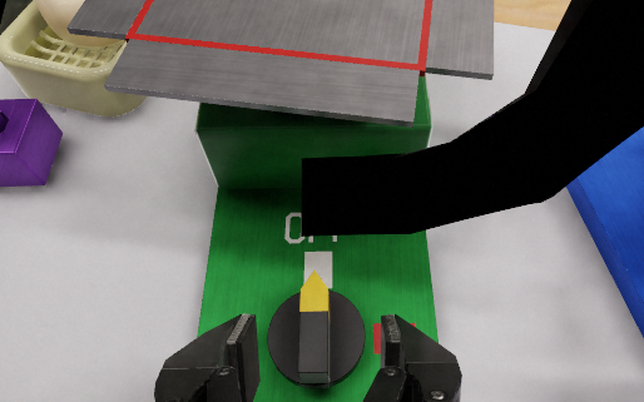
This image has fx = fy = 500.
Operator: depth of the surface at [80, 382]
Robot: The camera is 24.1 cm from the surface at [80, 382].
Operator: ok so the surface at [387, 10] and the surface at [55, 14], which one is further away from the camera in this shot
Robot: The surface at [55, 14], I'd say.
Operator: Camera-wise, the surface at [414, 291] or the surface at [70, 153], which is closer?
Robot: It's the surface at [414, 291].
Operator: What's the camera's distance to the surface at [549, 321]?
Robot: It's roughly 24.3 cm from the lens.
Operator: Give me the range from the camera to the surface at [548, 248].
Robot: About 26.3 cm from the camera.
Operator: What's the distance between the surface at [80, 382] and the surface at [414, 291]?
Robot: Just about 16.2 cm.
